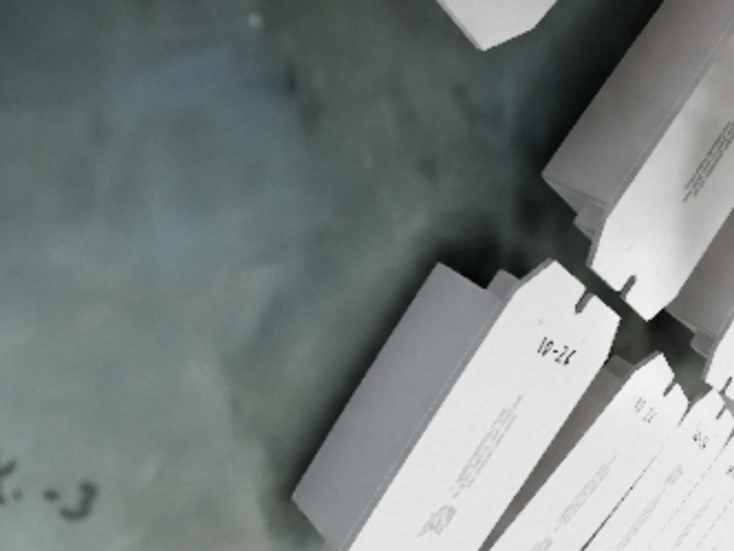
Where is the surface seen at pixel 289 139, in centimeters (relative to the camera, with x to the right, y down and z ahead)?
(-1.4, -2.3, 12.9)

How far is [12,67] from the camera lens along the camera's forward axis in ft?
0.326

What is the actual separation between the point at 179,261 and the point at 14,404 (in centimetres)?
3.7

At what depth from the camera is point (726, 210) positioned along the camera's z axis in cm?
16.6

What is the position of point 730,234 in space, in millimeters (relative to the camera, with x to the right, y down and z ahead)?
(104, -14, 200)

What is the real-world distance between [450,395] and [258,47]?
71 millimetres

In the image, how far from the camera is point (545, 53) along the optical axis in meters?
0.150

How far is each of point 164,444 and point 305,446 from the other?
32mm

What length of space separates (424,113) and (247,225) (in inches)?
1.54

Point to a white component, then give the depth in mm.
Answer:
(715,100), 147 mm

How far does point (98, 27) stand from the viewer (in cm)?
10.4

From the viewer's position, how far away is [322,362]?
0.151m

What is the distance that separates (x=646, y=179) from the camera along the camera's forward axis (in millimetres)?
146

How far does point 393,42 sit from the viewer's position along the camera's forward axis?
131 mm

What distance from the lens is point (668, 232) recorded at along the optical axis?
157 millimetres
